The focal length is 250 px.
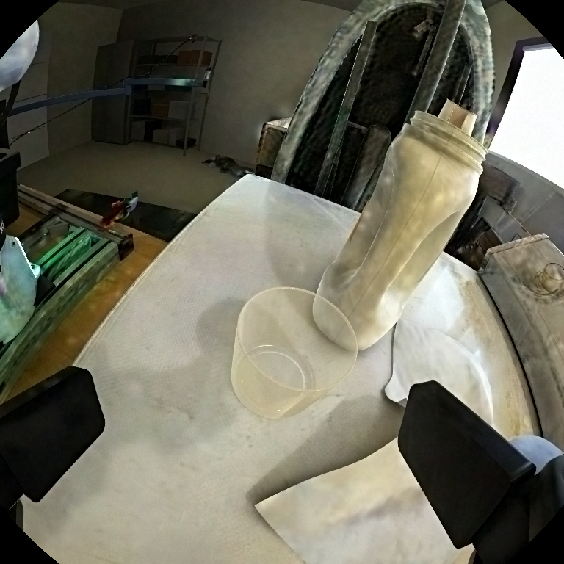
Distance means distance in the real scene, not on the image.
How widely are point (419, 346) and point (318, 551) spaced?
202 mm

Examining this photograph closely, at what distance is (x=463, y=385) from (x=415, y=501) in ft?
0.41

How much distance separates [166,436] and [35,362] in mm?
295

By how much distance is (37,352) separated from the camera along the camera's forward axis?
22.1 centimetres

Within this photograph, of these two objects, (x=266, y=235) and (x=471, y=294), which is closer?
(x=266, y=235)

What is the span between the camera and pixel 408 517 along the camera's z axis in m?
0.10

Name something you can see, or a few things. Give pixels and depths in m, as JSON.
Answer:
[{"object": "detergent bottle", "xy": [410, 186], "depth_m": 0.125}, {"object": "clear plastic measuring cup", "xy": [286, 340], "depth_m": 0.181}]

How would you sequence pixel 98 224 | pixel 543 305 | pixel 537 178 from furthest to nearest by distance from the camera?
pixel 537 178
pixel 98 224
pixel 543 305

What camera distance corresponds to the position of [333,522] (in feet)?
0.30

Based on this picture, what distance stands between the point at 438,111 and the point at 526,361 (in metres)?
0.44

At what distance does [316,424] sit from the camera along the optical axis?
146mm

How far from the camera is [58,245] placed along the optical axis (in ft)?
1.03

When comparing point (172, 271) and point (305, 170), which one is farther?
point (305, 170)

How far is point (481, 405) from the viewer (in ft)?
0.53

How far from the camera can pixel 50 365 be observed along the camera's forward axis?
0.22 m

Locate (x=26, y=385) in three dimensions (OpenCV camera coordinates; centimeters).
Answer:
(-34.4, 13.9, 18.4)

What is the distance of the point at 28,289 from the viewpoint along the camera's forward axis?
216mm

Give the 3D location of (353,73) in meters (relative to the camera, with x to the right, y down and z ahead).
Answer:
(0.109, -0.319, 0.272)
